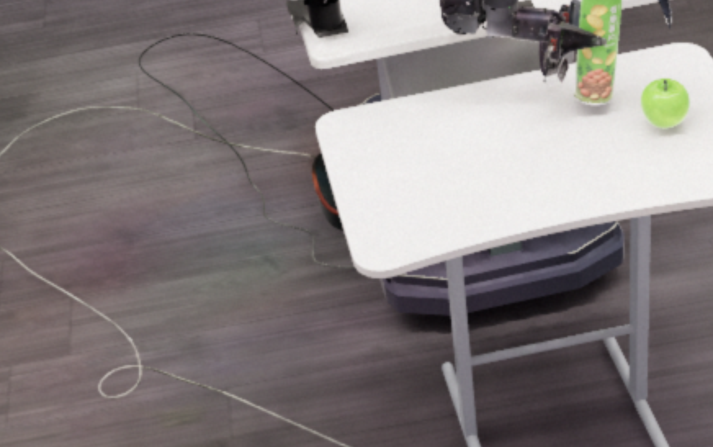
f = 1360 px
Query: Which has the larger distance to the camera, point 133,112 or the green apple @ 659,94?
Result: point 133,112
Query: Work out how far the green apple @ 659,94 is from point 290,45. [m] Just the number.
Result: 1.85
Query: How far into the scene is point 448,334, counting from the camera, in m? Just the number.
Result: 2.93
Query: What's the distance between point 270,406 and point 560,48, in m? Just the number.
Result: 1.01
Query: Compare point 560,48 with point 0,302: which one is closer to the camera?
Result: point 560,48
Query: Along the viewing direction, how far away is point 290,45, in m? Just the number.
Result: 3.95
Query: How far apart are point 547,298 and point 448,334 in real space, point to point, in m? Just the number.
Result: 0.24
